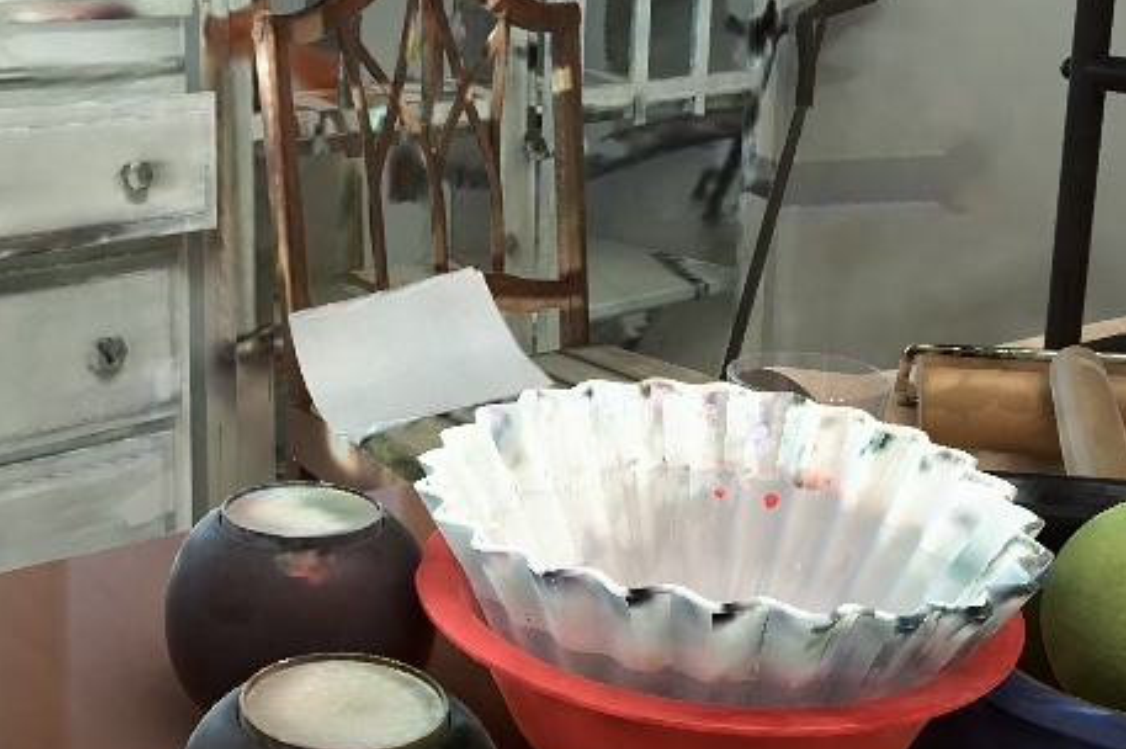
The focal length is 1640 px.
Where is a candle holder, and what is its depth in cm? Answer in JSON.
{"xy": [395, 700], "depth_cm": 32.8}
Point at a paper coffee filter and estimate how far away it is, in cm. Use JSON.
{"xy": [595, 481], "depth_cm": 46.6}
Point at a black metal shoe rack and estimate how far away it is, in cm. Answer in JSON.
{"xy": [1119, 72], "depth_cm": 62.4}
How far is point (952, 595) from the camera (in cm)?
40.3
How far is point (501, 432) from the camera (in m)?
0.459
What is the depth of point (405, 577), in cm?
40.8
